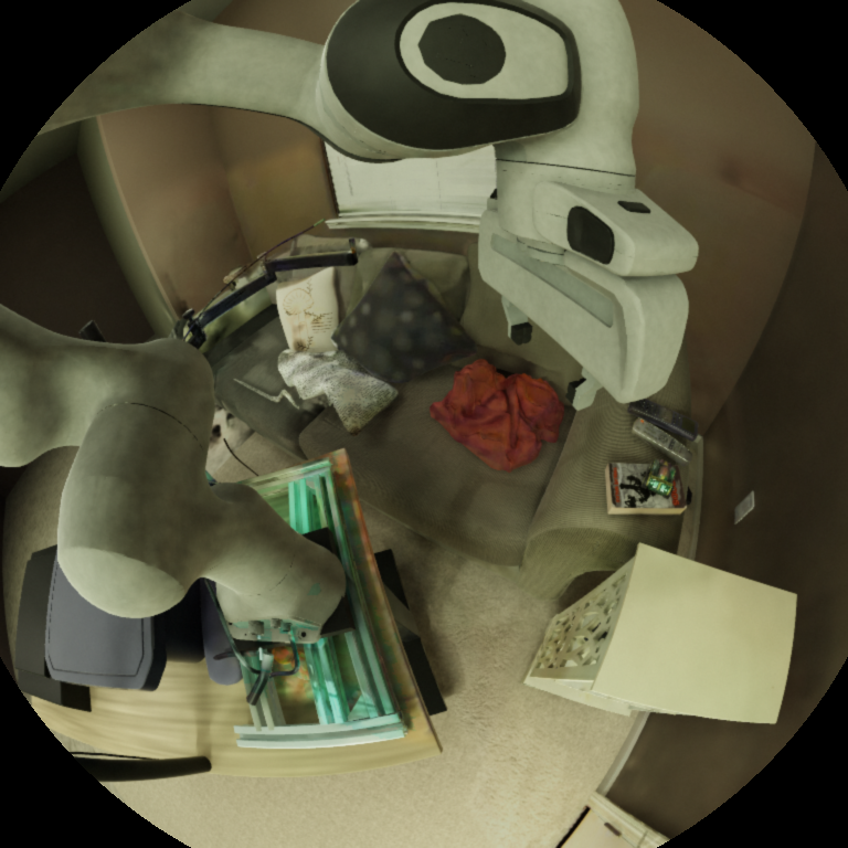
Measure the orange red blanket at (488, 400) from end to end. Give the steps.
Actual span ≈ 35.2 cm
Endpoints: (453, 374), (541, 441)
Apparent span = √((541 - 453)² + (441 - 374)²) = 111 px
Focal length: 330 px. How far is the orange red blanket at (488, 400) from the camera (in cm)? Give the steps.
Distance from the camera = focal length × actual span / apparent span = 330 × 35.2 / 111 = 104.6 cm
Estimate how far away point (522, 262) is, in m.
0.220
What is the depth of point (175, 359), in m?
0.222
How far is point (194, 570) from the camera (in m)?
0.172
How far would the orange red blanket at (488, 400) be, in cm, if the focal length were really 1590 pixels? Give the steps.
Distance from the camera = focal length × actual span / apparent span = 1590 × 35.2 / 111 = 504.2 cm
